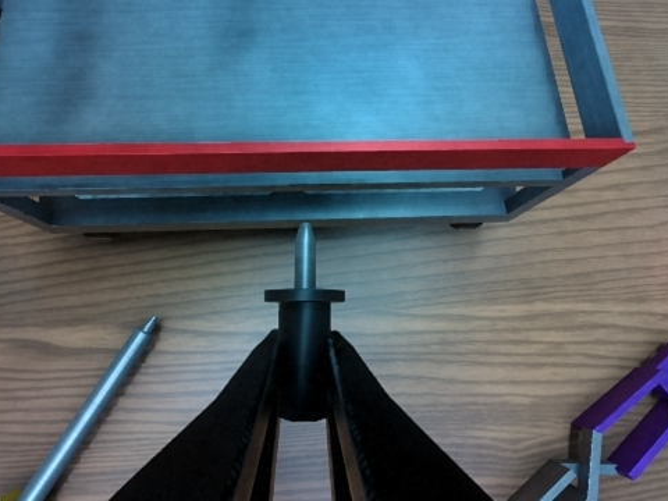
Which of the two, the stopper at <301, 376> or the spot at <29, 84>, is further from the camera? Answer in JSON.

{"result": "spot at <29, 84>"}

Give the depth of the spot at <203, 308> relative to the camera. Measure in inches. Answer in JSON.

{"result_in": 7.7}

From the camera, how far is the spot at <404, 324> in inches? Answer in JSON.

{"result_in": 8.1}

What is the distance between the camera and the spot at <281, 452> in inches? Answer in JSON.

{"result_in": 7.2}

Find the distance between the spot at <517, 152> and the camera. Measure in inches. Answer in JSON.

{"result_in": 4.7}

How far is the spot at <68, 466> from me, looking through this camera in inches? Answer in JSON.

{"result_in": 6.7}

